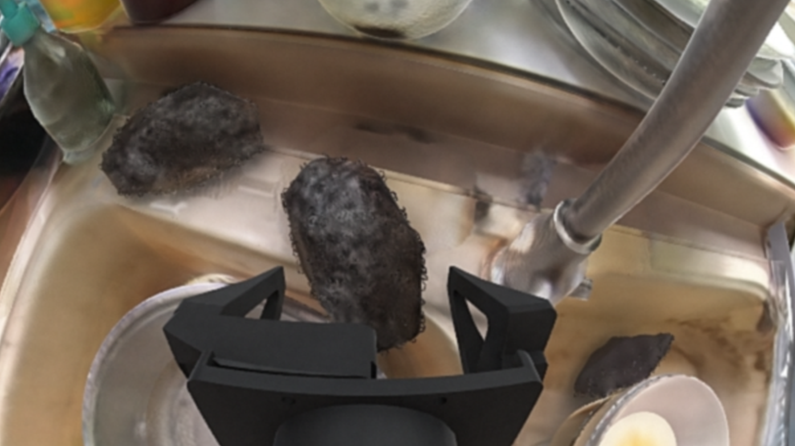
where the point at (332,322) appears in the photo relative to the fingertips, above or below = below
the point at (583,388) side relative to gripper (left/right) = right
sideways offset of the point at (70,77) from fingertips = 0.229 m left
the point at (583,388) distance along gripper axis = 0.007 m
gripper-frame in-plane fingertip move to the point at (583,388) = 0.198 m right, 0.147 m down
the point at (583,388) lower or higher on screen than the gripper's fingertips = lower
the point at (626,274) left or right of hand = right
